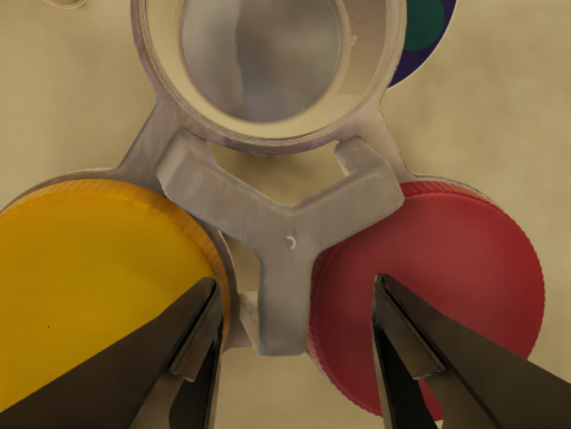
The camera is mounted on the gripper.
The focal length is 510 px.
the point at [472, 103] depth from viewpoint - 26.7 centimeters
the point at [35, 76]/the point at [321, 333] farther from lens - The point at [35, 76]
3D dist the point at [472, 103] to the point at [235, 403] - 20.5 centimeters
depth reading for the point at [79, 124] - 24.8 centimeters
